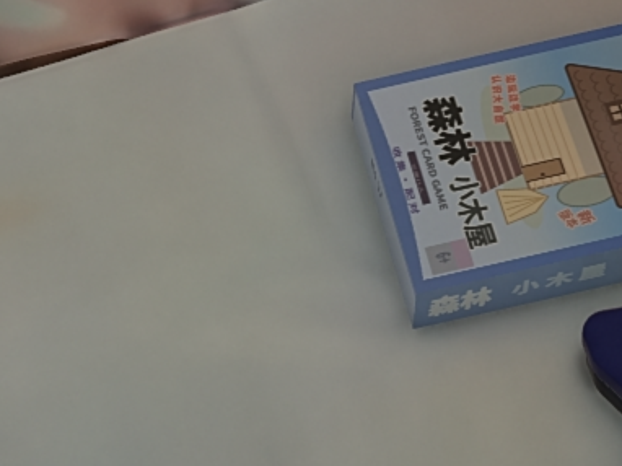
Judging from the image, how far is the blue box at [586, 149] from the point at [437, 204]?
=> approx. 7.7 cm
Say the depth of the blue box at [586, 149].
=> approx. 103.1 cm
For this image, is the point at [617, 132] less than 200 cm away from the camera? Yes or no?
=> yes
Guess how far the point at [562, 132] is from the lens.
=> approx. 103.8 cm
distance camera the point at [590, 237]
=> approx. 100.1 cm
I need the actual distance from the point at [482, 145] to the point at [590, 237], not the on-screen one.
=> approx. 7.4 cm
